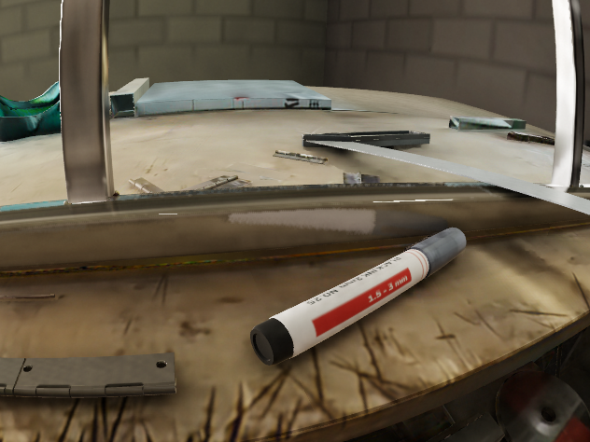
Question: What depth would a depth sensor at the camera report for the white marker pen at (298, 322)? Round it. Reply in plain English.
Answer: 12 centimeters.

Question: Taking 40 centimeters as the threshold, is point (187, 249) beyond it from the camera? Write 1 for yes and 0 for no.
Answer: 0

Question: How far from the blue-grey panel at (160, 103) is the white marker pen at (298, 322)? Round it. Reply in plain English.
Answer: Estimated: 59 centimeters.

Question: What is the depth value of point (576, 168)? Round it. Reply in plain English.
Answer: Somewhere near 28 centimeters.

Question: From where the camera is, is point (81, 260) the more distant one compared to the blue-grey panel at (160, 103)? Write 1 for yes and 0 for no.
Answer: 0

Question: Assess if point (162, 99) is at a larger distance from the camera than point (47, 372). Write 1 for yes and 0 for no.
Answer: 1

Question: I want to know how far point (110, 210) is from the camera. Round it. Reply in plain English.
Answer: About 16 centimeters from the camera.

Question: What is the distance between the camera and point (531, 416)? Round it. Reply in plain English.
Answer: 22 centimeters from the camera.

